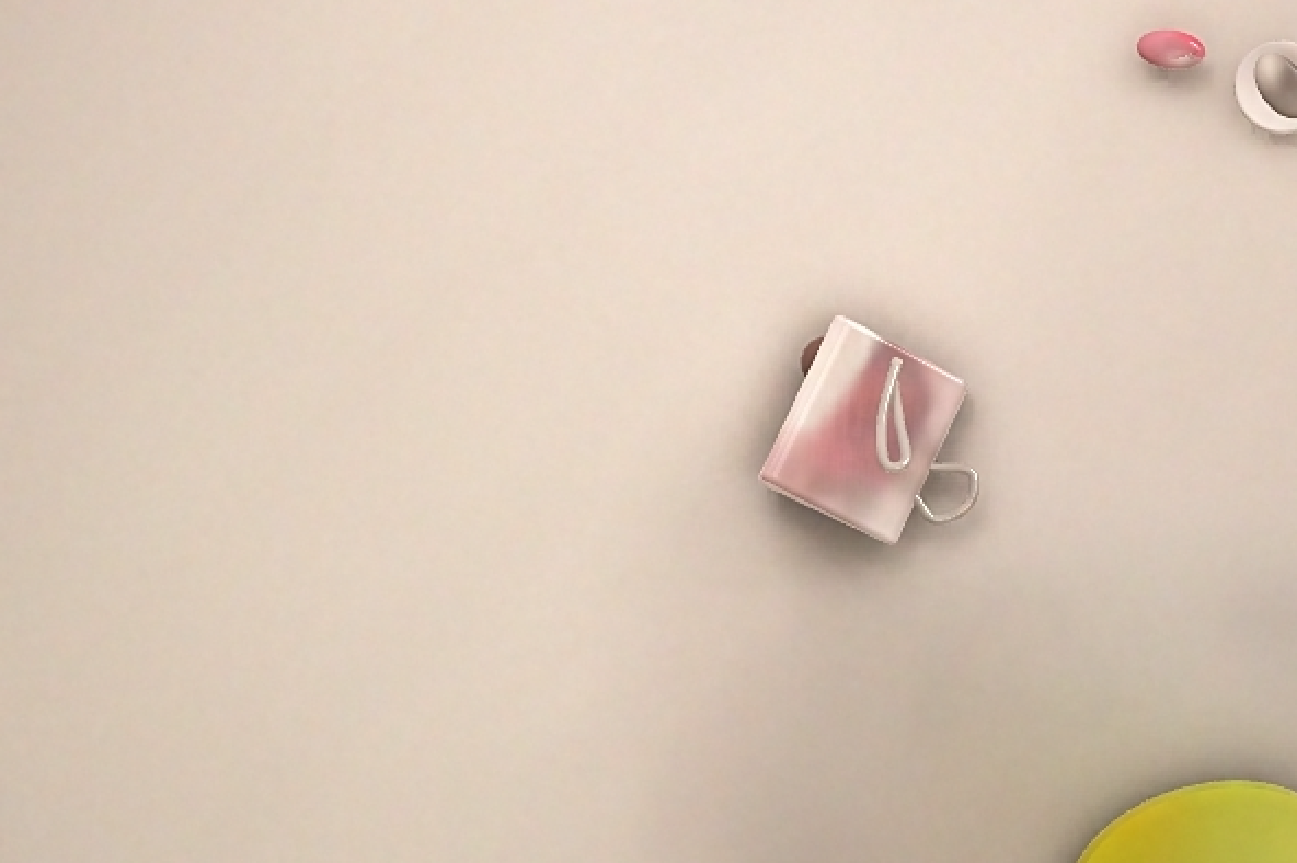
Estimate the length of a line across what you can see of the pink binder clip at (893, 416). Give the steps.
Physical size ≈ 3.2 cm
Endpoints: (843, 523), (921, 357)
Size in pixels = √((921 − 843)² + (523 − 357)²) = 183 px
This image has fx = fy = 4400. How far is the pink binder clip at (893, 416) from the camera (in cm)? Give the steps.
Depth = focal length × physical size / size in pixels = 4400 × 3.2 / 183 = 76.9 cm
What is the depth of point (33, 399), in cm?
78.4
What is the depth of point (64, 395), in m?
0.784
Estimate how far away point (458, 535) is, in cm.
78.2
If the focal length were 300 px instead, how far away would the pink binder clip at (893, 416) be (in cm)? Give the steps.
Depth = focal length × physical size / size in pixels = 300 × 3.2 / 183 = 5.2 cm
